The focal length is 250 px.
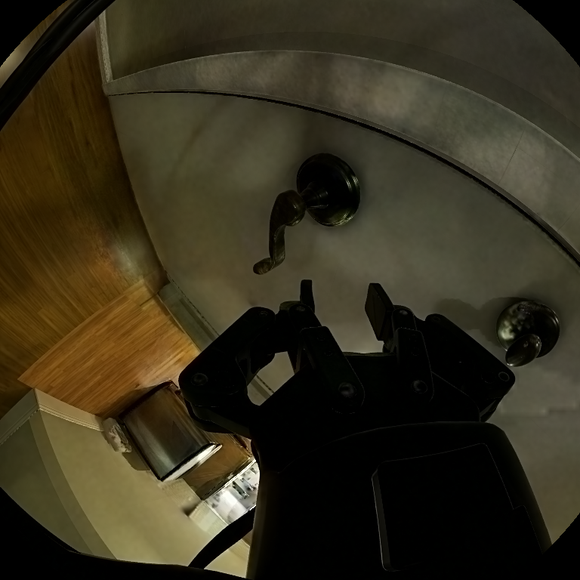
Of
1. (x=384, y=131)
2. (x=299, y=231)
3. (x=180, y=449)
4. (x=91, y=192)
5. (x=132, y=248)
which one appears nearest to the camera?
(x=384, y=131)

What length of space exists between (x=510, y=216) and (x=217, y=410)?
182mm

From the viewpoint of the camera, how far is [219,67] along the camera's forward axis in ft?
0.56

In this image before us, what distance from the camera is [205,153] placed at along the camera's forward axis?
0.31 m

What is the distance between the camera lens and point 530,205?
8.7 centimetres

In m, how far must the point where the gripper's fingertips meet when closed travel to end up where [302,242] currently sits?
0.12

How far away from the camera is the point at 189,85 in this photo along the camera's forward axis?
0.22 m

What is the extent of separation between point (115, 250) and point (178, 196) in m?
0.71

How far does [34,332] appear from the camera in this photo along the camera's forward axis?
737mm

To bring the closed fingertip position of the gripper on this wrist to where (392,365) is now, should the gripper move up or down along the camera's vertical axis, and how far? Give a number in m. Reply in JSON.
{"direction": "down", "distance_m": 0.028}

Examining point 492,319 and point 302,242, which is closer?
point 492,319

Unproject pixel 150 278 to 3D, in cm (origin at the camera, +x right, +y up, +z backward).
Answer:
(-73.8, 6.2, -119.6)

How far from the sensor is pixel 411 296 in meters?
0.20

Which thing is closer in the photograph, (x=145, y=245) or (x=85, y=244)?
(x=85, y=244)

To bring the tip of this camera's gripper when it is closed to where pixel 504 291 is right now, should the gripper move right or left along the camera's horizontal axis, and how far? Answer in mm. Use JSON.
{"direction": "right", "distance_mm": 117}

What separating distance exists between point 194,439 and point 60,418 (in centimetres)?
99.5

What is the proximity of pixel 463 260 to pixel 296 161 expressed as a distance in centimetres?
16.5

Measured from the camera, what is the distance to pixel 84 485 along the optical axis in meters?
0.68

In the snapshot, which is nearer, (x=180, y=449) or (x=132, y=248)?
(x=132, y=248)

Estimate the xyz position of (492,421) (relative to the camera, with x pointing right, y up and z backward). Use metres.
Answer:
(0.226, -0.147, -0.191)

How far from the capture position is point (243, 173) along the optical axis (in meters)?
0.28

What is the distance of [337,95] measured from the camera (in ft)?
0.43

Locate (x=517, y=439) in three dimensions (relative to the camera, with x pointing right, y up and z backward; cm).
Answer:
(26.2, -17.3, -16.7)

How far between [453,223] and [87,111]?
1.03 metres

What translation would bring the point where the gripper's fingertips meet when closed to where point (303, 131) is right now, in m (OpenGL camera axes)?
(-0.023, 0.136, -0.015)

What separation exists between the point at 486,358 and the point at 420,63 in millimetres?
164

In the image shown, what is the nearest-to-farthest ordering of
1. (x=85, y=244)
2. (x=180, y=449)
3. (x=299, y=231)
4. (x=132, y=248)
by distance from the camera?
(x=299, y=231) → (x=85, y=244) → (x=132, y=248) → (x=180, y=449)
